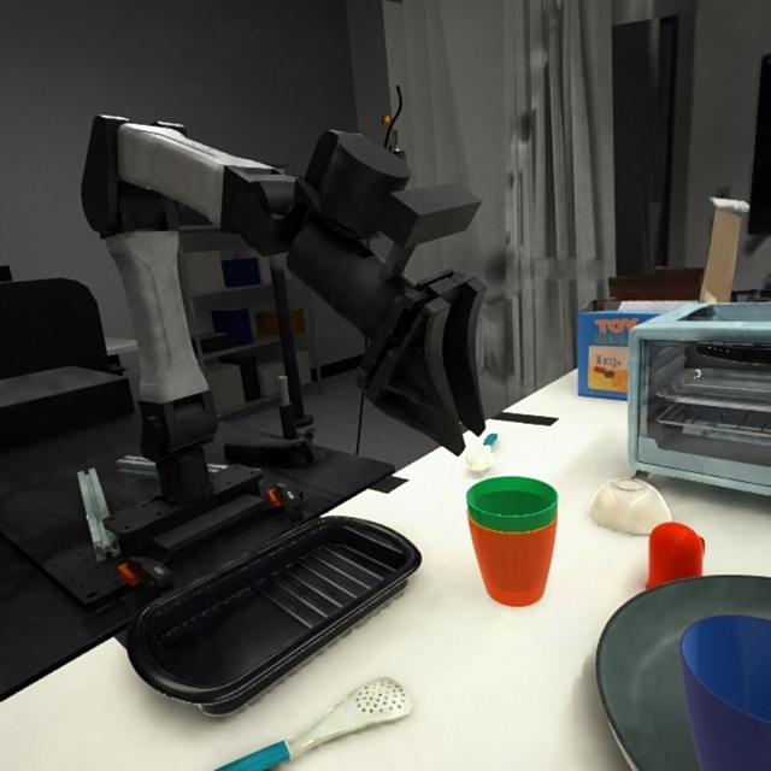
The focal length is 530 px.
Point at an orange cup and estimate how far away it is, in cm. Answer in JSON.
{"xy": [524, 558], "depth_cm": 43.3}
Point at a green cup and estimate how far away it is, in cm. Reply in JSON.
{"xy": [502, 500], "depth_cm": 49.8}
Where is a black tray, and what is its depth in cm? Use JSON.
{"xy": [170, 647], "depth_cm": 44.9}
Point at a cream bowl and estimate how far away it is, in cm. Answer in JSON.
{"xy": [610, 507], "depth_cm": 56.6}
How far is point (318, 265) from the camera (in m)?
0.414
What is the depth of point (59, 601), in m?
0.580
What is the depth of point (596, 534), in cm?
55.8
